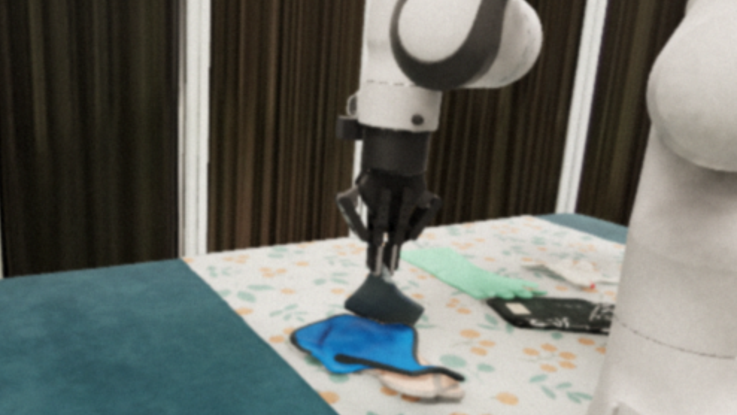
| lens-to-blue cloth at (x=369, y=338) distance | 713 mm. |
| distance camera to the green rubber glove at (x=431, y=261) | 1071 mm. |
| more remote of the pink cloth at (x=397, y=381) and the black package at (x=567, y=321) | The black package. |
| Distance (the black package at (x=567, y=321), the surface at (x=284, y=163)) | 813 mm. |
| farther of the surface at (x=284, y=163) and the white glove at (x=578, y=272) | The surface at (x=284, y=163). |
